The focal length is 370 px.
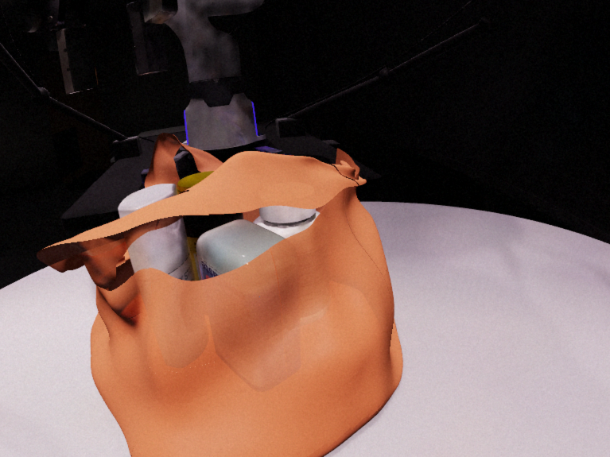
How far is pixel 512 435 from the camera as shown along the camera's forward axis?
0.165 meters

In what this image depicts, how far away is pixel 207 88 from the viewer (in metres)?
0.663

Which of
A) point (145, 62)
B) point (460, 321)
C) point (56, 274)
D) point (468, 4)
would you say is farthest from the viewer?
point (468, 4)

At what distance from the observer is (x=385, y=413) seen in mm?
194

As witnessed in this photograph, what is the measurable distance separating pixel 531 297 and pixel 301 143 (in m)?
0.803

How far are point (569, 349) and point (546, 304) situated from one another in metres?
0.057

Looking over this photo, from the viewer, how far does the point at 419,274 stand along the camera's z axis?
32.7 cm

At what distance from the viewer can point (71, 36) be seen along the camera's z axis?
151mm

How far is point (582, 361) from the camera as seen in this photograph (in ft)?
0.665

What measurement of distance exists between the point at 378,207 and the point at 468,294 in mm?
210

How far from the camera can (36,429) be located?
0.170m

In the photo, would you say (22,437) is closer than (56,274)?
Yes

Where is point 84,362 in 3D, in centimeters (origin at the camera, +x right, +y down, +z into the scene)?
(-16.6, 10.4, 23.3)

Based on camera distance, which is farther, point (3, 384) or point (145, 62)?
point (3, 384)

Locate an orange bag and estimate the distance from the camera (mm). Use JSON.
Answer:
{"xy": [167, 349], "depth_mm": 152}

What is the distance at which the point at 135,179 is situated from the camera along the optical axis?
74.8 centimetres

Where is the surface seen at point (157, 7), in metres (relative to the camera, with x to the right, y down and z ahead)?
(-0.065, -0.103, 0.140)

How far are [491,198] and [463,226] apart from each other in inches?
34.58
